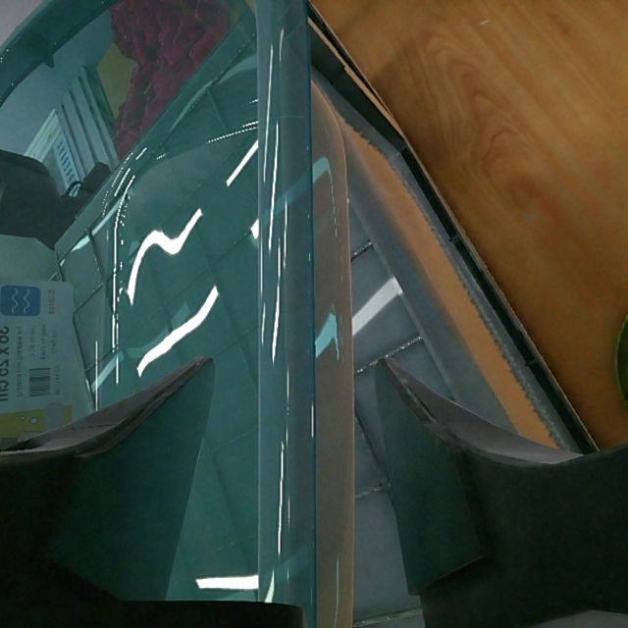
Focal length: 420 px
Is the point at (436,70) in excess of 0.23 m from the lens? True or false?
True
Does the point at (185,428) lie farther from the camera than the point at (449,266)? True or false?
False
Give me the depth of the point at (593,112). Measure in meters. Number only.
0.295
